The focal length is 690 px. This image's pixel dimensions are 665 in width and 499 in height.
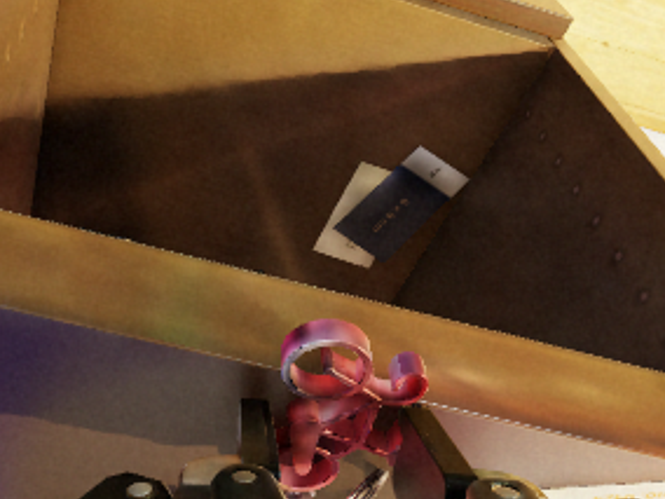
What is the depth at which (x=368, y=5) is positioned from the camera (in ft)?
1.625

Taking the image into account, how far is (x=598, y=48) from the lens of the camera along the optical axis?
1.765 meters

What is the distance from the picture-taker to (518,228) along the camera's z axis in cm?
50.8

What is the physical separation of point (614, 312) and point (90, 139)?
375 mm

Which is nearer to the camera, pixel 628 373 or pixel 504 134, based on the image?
pixel 628 373

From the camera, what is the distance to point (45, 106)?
0.504m

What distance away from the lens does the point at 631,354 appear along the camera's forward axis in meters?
0.383

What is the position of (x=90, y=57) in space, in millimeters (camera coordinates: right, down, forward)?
(-175, -138, 487)

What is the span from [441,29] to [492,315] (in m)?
0.197

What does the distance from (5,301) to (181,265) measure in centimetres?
4.6

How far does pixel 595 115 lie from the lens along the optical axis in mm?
468

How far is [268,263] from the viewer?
62.0cm

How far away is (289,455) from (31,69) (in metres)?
0.336

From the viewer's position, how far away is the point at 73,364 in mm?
148

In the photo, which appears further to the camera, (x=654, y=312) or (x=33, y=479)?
(x=654, y=312)

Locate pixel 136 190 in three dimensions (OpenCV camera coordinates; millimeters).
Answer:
(-163, -49, 559)
